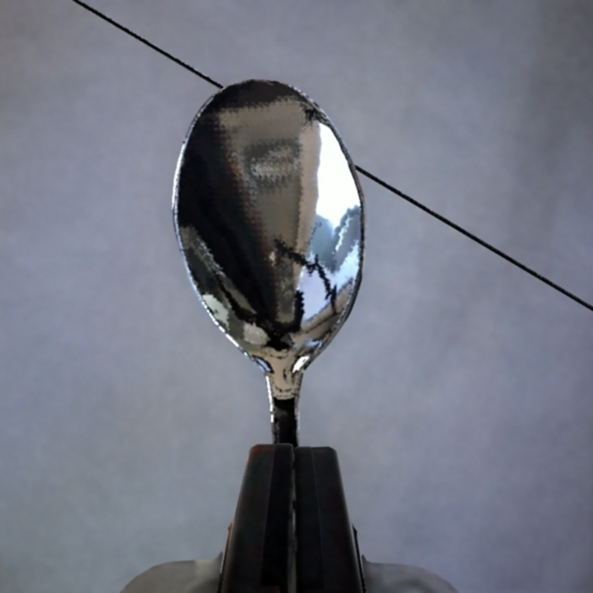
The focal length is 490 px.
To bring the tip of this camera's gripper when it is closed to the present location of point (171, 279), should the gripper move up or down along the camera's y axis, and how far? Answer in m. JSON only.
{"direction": "up", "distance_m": 0.042}

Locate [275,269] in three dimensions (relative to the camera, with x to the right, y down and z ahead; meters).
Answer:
(-0.004, -0.006, 0.102)

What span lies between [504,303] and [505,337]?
0.012 metres

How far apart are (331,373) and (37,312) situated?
4.32 inches

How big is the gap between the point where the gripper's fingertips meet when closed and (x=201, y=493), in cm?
10.3

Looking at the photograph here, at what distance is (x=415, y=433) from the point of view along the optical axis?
0.179 meters

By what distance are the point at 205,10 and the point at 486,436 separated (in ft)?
0.611

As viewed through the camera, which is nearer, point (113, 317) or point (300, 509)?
point (300, 509)

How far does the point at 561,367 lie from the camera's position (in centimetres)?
17.9

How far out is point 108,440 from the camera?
179mm

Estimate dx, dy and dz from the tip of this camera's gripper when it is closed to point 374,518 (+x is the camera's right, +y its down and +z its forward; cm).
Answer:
(2.9, 4.4, 9.1)

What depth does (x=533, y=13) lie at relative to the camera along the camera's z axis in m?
0.180

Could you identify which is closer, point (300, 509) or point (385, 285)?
point (300, 509)

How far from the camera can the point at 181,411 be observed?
0.179 m

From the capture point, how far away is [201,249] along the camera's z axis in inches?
3.81

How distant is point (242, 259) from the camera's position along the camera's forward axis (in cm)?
10.0

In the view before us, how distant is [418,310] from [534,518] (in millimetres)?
86

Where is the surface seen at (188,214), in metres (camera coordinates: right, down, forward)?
(-0.020, -0.015, 0.093)

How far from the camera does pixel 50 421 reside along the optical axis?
0.588 feet

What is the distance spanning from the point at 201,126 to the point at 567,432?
0.168 m

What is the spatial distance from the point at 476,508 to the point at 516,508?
1.5cm

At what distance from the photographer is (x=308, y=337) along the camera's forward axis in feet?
0.345

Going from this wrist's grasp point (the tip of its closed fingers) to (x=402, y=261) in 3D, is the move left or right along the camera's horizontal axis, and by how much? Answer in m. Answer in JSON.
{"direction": "right", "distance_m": 0.039}

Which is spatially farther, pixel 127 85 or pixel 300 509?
pixel 127 85

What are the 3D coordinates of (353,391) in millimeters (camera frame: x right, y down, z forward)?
(21, 35, 179)
